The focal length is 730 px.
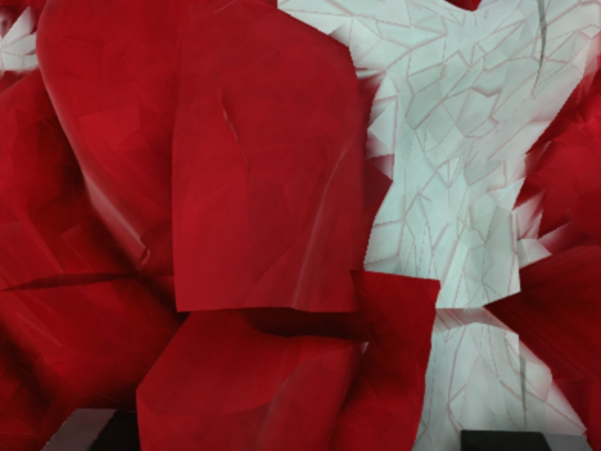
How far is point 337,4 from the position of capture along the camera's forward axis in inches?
2.77

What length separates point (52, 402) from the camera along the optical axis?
96 mm

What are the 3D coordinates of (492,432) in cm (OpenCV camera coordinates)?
(2.3, 2.4, 8.5)

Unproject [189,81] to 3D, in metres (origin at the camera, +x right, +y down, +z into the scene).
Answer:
(-0.009, -0.012, 0.061)

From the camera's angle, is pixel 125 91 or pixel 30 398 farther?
pixel 30 398

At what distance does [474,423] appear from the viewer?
0.290 feet

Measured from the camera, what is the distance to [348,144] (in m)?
0.064

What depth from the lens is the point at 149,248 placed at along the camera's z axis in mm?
81

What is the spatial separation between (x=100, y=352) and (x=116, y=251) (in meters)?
0.014

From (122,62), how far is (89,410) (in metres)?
0.043

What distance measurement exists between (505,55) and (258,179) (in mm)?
43

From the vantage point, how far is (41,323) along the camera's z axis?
0.306ft

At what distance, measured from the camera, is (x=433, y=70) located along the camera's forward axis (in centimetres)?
7.3

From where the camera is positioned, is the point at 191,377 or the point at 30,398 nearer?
the point at 191,377

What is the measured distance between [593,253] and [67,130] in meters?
0.070

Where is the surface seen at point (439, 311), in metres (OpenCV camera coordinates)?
(0.020, 0.012, 0.102)

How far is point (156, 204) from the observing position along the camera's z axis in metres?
0.071

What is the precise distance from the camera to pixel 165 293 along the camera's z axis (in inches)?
3.72

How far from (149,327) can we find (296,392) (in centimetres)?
3.0
